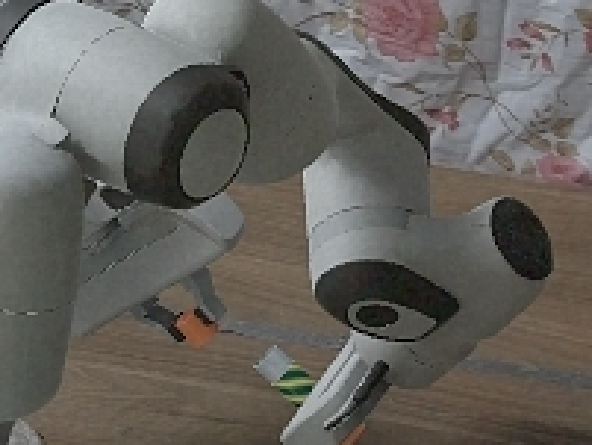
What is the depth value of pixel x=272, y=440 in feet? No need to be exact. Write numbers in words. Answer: fifteen feet
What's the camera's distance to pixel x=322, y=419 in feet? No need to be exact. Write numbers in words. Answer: fourteen feet
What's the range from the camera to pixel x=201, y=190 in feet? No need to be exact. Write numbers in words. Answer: thirteen feet
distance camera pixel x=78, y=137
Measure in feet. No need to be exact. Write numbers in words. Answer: thirteen feet
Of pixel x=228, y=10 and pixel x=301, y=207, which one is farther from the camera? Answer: pixel x=301, y=207
